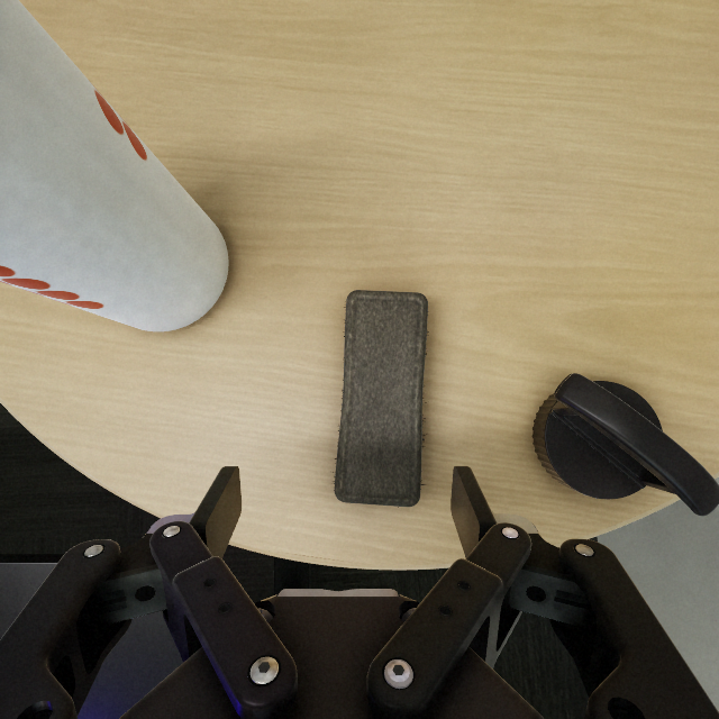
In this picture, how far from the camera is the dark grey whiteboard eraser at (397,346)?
roughly 25 cm
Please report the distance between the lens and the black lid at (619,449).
roughly 24 cm
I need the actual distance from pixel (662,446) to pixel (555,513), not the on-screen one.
roughly 9 cm
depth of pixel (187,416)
roughly 28 cm
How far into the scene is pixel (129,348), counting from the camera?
roughly 29 cm
